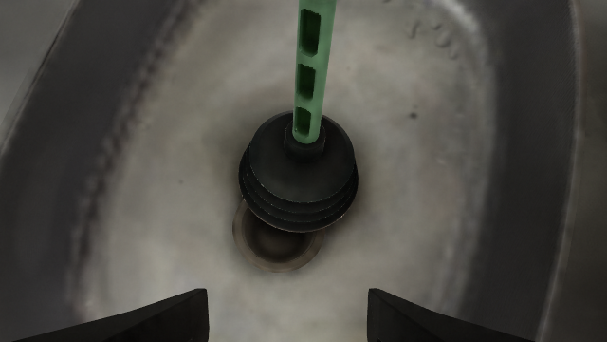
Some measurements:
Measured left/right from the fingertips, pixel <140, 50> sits 13 centimetres to the left.
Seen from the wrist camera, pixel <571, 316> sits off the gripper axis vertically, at 6 centimetres down.
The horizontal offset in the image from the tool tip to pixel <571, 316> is 14 centimetres to the right.
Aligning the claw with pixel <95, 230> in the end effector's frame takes 15 centimetres to the left and 5 centimetres down.
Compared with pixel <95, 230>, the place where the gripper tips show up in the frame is lower.
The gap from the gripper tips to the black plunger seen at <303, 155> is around 17 centimetres.
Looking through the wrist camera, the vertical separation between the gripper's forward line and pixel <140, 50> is 8 centimetres up.
